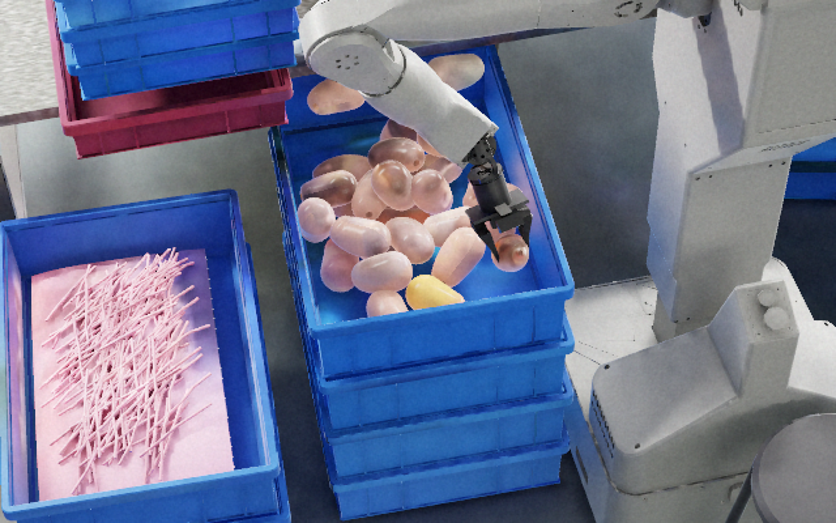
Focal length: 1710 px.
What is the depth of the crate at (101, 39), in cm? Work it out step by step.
Physical span ≈ 38.3 cm
Opposite edges: (60, 35), (296, 33)
Apparent span = √((296 - 60)² + (35 - 33)²) = 236 px
Distance = focal length · physical span / apparent span = 1710 · 38.3 / 236 = 277.5 cm
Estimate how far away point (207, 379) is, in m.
2.939
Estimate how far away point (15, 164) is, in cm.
362.7
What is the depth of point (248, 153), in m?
4.007
